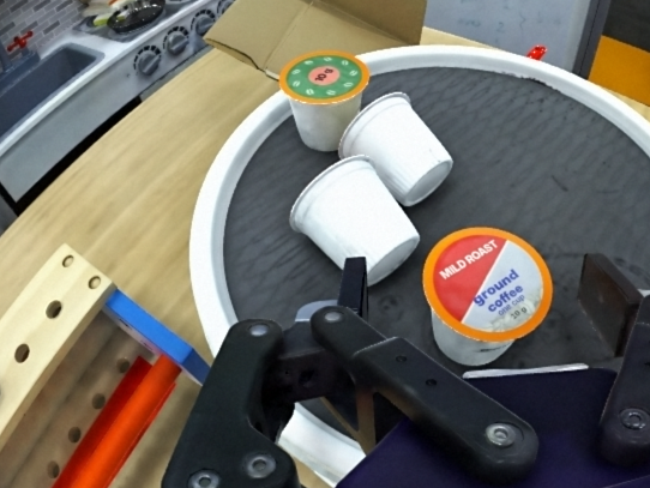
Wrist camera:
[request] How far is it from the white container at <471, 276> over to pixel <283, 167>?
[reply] 14.1 cm
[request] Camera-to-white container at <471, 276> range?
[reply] 16.6 cm
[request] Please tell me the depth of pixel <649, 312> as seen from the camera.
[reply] 10.0 cm
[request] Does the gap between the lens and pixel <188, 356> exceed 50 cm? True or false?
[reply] false
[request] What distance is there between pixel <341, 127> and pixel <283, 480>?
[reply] 21.4 cm
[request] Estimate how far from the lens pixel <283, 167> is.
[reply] 26.8 cm
